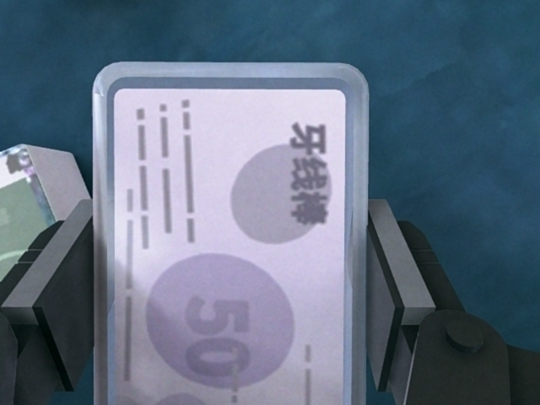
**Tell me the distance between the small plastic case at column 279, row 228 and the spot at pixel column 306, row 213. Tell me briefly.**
About 0.006 m.

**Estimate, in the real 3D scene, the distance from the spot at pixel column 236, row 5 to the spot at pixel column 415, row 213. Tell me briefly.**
~0.134 m

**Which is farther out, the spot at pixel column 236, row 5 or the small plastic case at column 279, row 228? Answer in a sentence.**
The spot at pixel column 236, row 5 is further away.

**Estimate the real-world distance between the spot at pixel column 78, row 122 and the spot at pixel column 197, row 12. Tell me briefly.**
Around 0.080 m, point to point.

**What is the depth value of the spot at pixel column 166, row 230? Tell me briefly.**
0.087 m from the camera.

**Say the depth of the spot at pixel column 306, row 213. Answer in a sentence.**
The camera is 0.087 m from the spot at pixel column 306, row 213.

